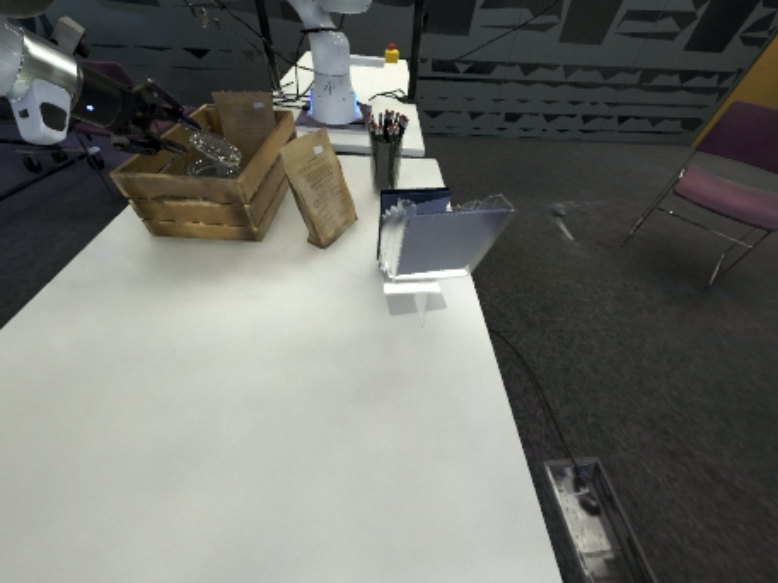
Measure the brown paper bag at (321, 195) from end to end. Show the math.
Physical size ~ 20.4 cm
Edges: (302, 136), (336, 240)
Size in pixels = sqrt((336 - 302)**2 + (240 - 136)**2) = 109 px
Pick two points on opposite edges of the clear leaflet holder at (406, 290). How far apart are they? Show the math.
Physical size ~ 14.5 cm
Edges: (385, 209), (470, 272)
Size in pixels = sqrt((470 - 385)**2 + (272 - 209)**2) = 106 px
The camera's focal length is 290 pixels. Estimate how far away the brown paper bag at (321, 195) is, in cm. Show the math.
Depth = focal length * physical size / size in pixels = 290 * 20.4 / 109 = 54.3 cm
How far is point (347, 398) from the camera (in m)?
0.40
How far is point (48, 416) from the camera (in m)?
0.36
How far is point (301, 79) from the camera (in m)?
1.34
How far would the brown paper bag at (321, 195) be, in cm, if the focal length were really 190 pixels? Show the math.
Depth = focal length * physical size / size in pixels = 190 * 20.4 / 109 = 35.6 cm
